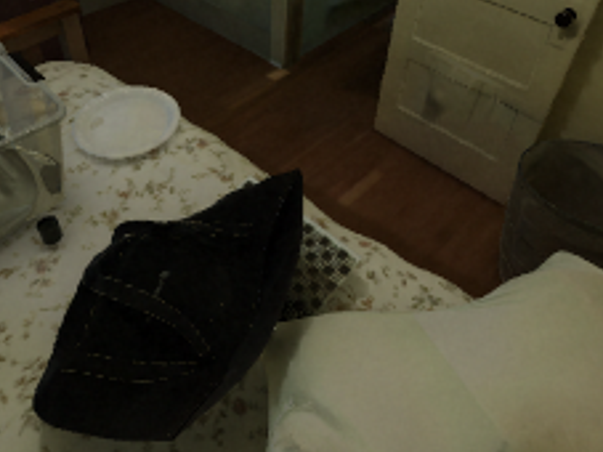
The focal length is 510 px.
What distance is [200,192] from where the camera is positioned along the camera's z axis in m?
1.10

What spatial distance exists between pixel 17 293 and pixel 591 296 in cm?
94.9

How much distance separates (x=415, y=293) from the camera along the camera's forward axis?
39.69 inches

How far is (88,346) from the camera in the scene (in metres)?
0.79

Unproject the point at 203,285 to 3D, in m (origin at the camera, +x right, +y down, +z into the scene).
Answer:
(-0.155, 0.078, 0.814)

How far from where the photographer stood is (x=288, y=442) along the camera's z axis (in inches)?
23.77

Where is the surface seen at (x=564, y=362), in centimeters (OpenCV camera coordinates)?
(33.1, 15.9, 70.1)

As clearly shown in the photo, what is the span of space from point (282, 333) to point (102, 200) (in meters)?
0.52

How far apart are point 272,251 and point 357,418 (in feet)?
0.98

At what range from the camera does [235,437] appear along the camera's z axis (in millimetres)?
827

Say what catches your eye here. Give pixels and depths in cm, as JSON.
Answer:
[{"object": "paper plate", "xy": [118, 134], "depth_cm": 119.0}, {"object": "black bag", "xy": [144, 336], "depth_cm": 77.6}]

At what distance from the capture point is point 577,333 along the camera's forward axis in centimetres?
74.0

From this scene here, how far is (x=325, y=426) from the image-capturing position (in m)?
0.62

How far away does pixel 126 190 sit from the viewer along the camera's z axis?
109.7 centimetres
